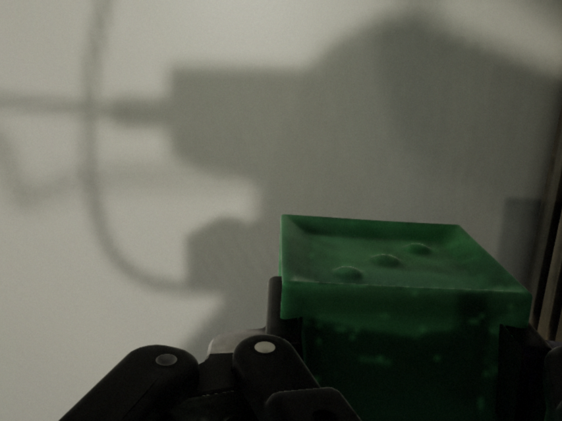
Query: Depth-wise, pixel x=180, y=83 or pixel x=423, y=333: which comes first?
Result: Pixel x=423, y=333.
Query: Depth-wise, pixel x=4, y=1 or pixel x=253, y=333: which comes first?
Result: Pixel x=253, y=333.
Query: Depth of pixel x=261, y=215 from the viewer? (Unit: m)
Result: 0.341 metres.
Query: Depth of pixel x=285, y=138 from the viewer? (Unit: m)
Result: 0.330 metres.
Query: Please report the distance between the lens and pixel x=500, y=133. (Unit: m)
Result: 0.334 metres.
